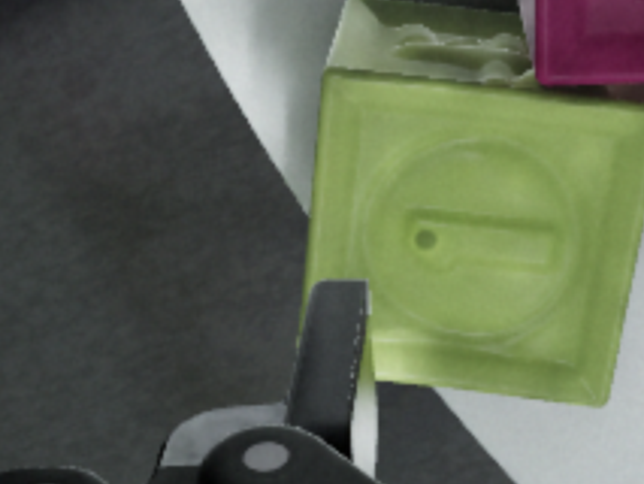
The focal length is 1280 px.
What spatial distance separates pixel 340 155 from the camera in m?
0.199

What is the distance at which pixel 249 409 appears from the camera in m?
0.131

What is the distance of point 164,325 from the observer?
111.2cm

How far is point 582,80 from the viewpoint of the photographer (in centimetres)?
18.7

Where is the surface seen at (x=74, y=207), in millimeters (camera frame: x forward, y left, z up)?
(1075, 203, 29)

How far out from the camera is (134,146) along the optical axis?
1048 millimetres

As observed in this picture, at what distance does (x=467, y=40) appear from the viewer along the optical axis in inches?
8.86

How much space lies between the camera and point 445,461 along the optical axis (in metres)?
1.143

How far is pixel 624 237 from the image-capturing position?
0.652ft

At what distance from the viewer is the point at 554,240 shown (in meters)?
0.203

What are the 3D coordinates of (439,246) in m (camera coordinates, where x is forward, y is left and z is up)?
(0.204, -0.019, -0.001)
